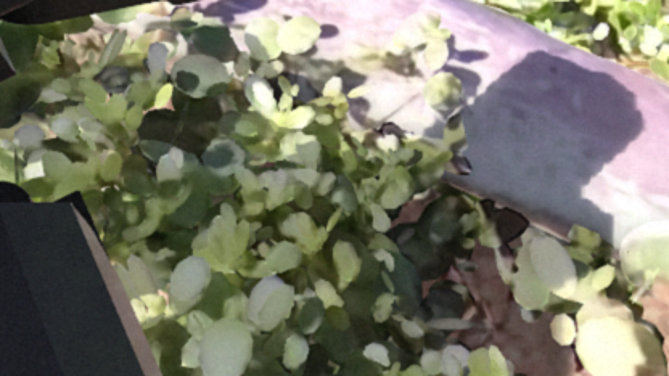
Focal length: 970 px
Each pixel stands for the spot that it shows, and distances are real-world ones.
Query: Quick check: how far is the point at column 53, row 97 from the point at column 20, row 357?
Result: 18.3cm.
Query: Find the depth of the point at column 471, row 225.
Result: 37.8cm.
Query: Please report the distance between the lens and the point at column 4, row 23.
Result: 30.8cm.
